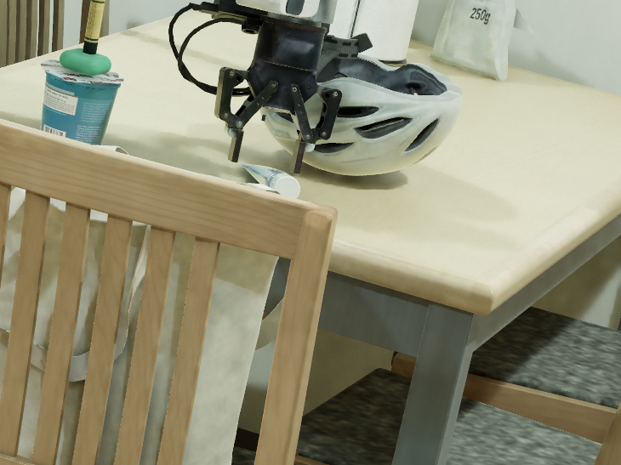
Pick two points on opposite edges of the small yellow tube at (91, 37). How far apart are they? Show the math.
Actual size: about 5.2 cm
Edges: (89, 54), (96, 10)
Apparent size = sqrt((96 - 89)^2 + (54 - 10)^2) = 45 px
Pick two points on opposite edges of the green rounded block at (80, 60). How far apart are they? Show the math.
Actual size: about 5.8 cm
Edges: (61, 53), (109, 70)
Apparent size = sqrt((109 - 61)^2 + (70 - 53)^2) = 51 px
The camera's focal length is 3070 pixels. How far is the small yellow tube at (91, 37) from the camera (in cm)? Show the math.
Depth = focal length * actual size / apparent size = 3070 * 5.2 / 45 = 354.8 cm
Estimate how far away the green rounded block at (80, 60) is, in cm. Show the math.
Depth = focal length * actual size / apparent size = 3070 * 5.8 / 51 = 349.1 cm
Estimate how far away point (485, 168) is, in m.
3.837
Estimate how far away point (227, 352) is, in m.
3.195
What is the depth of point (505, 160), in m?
3.911
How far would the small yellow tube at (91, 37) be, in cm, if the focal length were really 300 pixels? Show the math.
Depth = focal length * actual size / apparent size = 300 * 5.2 / 45 = 34.7 cm
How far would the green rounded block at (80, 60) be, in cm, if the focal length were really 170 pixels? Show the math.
Depth = focal length * actual size / apparent size = 170 * 5.8 / 51 = 19.3 cm
